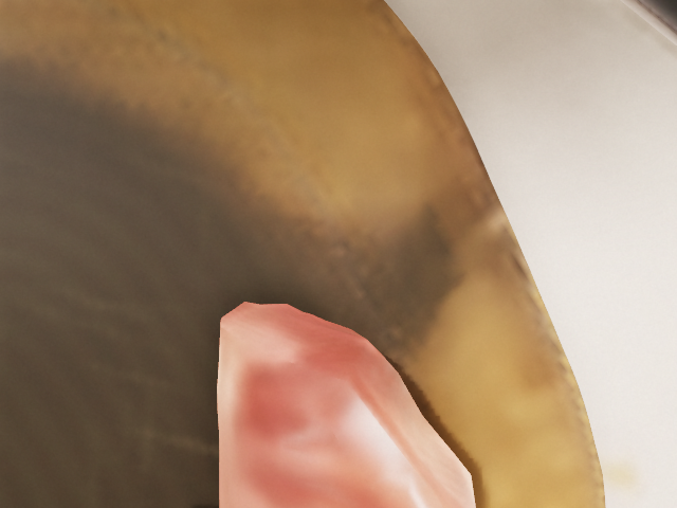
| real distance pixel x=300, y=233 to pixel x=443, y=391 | 3.3 cm |
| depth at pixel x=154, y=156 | 10.7 cm |
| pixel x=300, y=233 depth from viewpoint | 11.2 cm |
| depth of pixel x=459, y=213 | 11.6 cm |
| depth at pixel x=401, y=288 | 11.6 cm |
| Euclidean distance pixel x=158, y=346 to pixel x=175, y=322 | 0.4 cm |
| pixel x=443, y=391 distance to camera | 12.0 cm |
